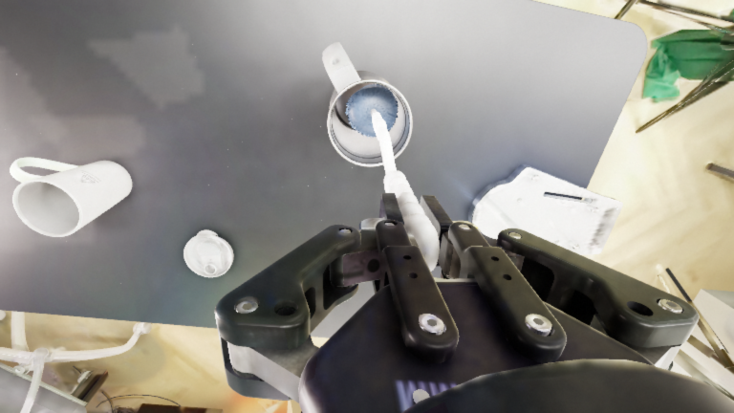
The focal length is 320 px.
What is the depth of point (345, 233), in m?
0.118
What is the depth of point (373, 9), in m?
0.476
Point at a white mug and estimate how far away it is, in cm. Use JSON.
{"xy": [49, 202], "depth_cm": 47.8}
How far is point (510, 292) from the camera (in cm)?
8.6
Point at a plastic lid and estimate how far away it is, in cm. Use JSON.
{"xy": [201, 249], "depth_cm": 60.2}
